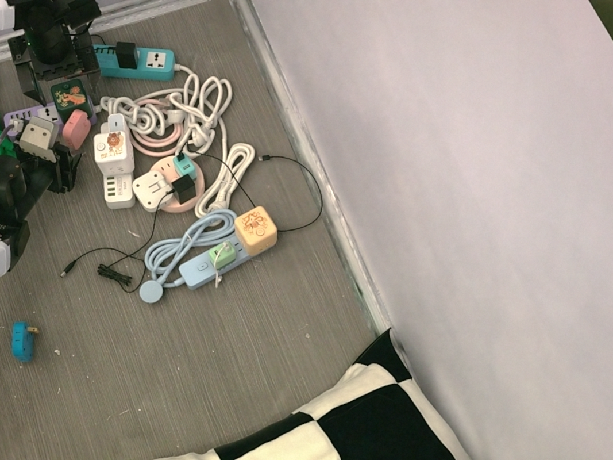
Tell me the distance between the point at (x=179, y=23) and the dark green cube plug at (x=63, y=91).
30 centimetres

Figure out whether the point at (x=179, y=23) or the yellow-orange cube plug at (x=251, y=234) is nearer the camera.
The yellow-orange cube plug at (x=251, y=234)

How much distance lies between the pink plug adapter at (x=72, y=131) and the yellow-orange cube plug at (x=251, y=234), point to point?
37 centimetres

How far does the point at (x=439, y=444) sit from the point at (x=413, y=387)?
11 centimetres

At what distance from the camera does the dark green cube plug at (x=63, y=91) appear?
152 centimetres

